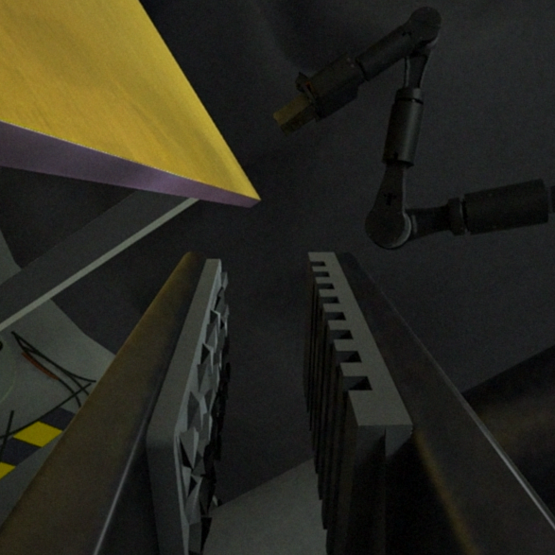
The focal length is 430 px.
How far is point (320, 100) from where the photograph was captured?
718mm

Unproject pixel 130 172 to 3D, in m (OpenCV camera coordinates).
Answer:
(-0.093, -0.067, 0.276)

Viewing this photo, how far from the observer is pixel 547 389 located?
341 mm

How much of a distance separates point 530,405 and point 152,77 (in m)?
0.482

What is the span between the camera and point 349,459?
0.113ft

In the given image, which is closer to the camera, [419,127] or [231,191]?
[231,191]

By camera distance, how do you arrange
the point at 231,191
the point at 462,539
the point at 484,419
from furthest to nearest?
the point at 231,191 > the point at 484,419 > the point at 462,539

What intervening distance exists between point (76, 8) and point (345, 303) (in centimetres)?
39.3

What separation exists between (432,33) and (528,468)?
2.275 feet

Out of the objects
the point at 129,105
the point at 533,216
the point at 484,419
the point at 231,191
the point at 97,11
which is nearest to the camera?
the point at 129,105

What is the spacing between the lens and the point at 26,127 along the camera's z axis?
169 mm

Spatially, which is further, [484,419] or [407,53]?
[407,53]

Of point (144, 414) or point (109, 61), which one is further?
point (109, 61)

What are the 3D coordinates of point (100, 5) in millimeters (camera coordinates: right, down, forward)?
(-174, -269, 431)

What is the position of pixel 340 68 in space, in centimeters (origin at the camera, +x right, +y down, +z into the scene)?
(10.2, -33.7, 69.8)

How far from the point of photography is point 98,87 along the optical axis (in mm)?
280

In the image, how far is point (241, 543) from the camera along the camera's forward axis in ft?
1.239

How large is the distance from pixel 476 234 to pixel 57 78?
0.741 metres

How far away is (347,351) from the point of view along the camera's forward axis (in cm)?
4.0

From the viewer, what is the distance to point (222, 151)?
659 millimetres

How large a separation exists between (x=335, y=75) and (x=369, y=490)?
75.6cm

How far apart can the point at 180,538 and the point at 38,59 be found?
0.816 feet

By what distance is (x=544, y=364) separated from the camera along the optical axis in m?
0.365
